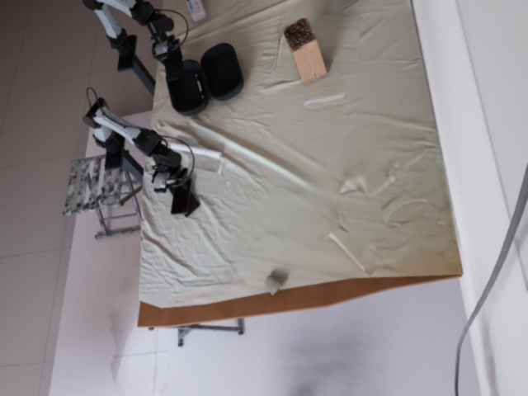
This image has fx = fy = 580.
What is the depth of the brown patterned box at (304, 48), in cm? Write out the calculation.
Real size ~ 25.0 cm
Opposite edges: (294, 21), (316, 79)
Size in pixels = sqrt((316 - 294)**2 + (79 - 21)**2) = 62 px
Distance from the camera = focal length * real size / size in pixels = 580 * 25.0 / 62 = 233.9 cm
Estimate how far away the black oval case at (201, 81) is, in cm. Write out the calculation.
Real size ~ 34.4 cm
Opposite edges: (170, 96), (239, 64)
Size in pixels = sqrt((239 - 170)**2 + (96 - 64)**2) = 76 px
Distance from the camera = focal length * real size / size in pixels = 580 * 34.4 / 76 = 262.5 cm
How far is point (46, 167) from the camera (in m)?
3.394
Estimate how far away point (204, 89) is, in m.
2.574
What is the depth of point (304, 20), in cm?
230.6
